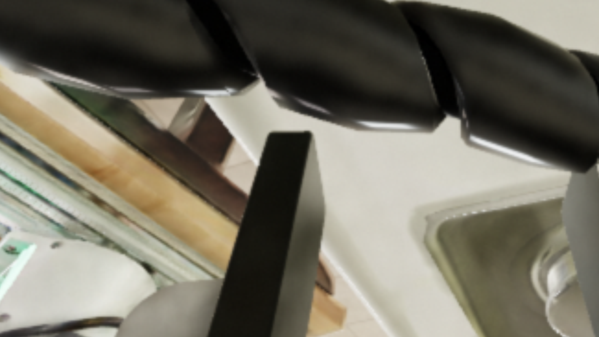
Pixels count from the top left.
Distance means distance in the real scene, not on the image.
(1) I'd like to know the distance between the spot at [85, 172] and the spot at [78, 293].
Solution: 11.9 centimeters.
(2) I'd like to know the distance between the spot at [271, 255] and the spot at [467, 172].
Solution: 23.3 centimeters.
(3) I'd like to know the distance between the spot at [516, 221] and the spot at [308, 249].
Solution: 27.9 centimeters.
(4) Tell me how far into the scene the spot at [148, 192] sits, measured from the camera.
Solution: 62.9 centimeters.
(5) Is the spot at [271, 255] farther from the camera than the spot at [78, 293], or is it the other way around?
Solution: The spot at [78, 293].
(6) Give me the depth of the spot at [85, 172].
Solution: 62.1 centimeters.
